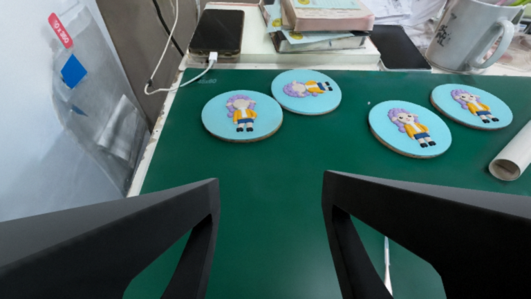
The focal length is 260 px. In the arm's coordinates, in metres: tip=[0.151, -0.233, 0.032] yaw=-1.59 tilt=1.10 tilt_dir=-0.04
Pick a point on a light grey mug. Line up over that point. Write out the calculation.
Light grey mug: at (464, 25)
Going straight down, the gripper lands at: (261, 287)
Offset right in the image ≈ 0.293 m
Offset up in the image ≈ 0.334 m
Image right, in the arm's axes = (cos(yaw), sin(yaw)) = (cos(-1.59), sin(-1.59)) = (-0.019, -1.000)
Image up, in the arm's axes = (-sin(yaw), cos(yaw)) = (1.000, -0.019)
Move = offset right * image right + offset up * image up = 0.293 * (-0.019, -1.000) + 0.334 * (1.000, -0.019) = (0.328, -0.299) m
Target = tip + move = (0.151, -0.233) + (0.328, -0.299) = (0.479, -0.532) m
Length of the move = sqrt(0.328^2 + (-0.299)^2) = 0.444 m
Already lined up (within 0.02 m)? 0.444 >= 0.02, so no
